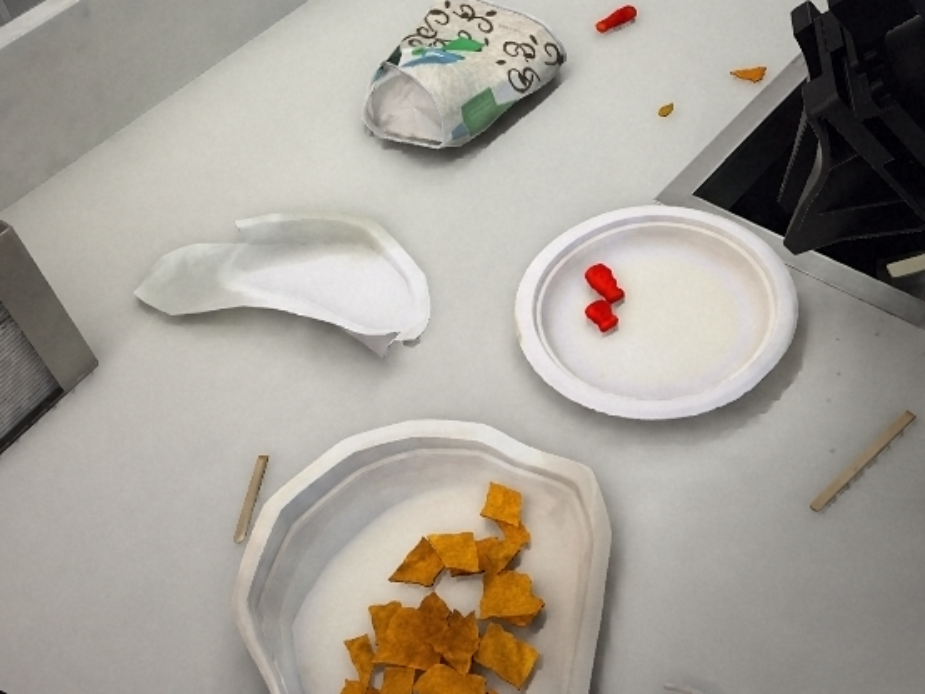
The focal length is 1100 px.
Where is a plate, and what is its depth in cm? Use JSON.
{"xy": [334, 514], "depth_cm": 52.2}
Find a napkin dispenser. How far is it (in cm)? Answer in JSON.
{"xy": [62, 346], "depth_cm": 59.5}
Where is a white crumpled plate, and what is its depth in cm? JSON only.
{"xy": [324, 251], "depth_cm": 66.4}
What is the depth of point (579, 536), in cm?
51.2
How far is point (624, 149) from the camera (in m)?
0.701
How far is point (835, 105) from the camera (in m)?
0.479
